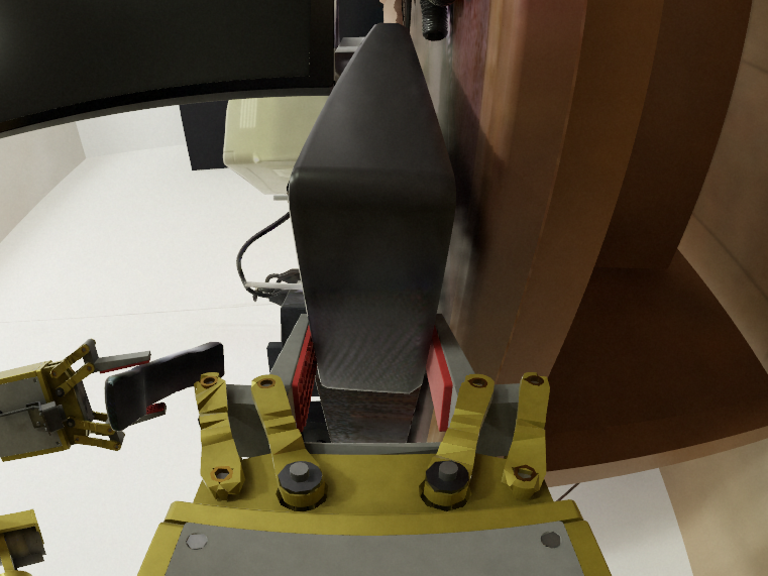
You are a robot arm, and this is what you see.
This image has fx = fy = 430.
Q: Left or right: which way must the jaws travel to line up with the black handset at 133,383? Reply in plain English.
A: Relative to my fingers, the black handset at 133,383 is on my left.
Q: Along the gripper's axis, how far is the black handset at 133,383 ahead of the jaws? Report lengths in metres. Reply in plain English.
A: The gripper's remaining advance to be level with the black handset at 133,383 is 0.122 metres.
